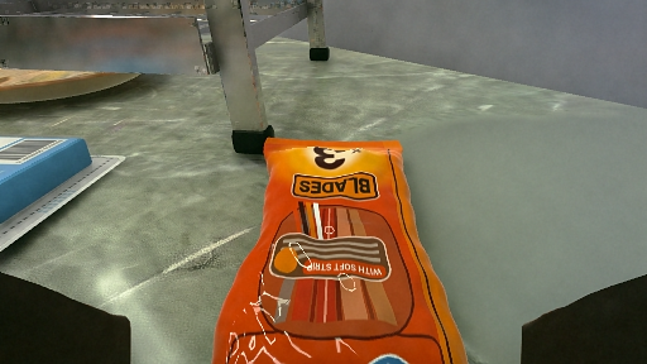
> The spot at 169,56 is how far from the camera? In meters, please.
About 0.178 meters.
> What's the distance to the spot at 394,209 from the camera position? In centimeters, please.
About 12.5 centimeters.
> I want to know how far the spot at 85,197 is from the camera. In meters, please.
About 0.173 meters.
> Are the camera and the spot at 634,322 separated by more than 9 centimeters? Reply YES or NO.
NO.
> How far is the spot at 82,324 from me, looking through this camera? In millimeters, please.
About 60 millimeters.
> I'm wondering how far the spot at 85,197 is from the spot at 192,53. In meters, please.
About 0.089 meters.
